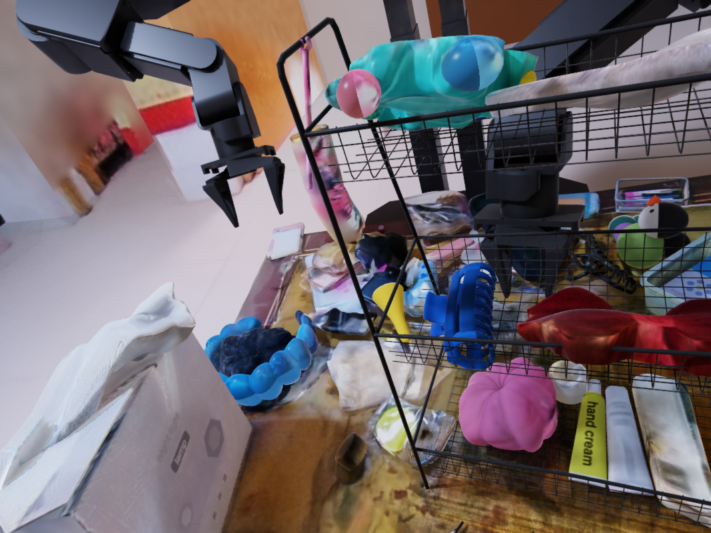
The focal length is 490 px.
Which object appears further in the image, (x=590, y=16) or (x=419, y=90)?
(x=590, y=16)

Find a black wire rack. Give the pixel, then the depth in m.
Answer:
(312, 148), 0.326 m

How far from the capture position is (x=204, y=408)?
1.778 feet

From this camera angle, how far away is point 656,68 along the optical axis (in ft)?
0.79

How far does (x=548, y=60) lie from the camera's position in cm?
46.3

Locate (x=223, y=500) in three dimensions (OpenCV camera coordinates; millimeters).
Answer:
(-151, 267, 553)

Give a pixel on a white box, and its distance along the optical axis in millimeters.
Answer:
[131, 440], 418 millimeters

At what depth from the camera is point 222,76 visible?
2.242 ft

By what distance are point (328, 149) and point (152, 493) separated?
1.134ft

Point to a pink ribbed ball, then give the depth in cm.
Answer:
(518, 402), 49.0 cm

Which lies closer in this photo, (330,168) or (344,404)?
(330,168)

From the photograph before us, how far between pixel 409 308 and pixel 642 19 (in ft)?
1.38

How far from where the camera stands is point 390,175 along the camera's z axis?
429 millimetres

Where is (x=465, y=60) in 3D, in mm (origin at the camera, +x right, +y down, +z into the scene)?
(52, -98, 236)

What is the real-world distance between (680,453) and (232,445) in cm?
46.1

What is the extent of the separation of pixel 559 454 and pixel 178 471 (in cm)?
37.9

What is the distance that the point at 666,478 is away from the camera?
1.427 feet

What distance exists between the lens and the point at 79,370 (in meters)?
0.42

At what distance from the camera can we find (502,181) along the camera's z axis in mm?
504

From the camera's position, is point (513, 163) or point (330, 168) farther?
point (513, 163)
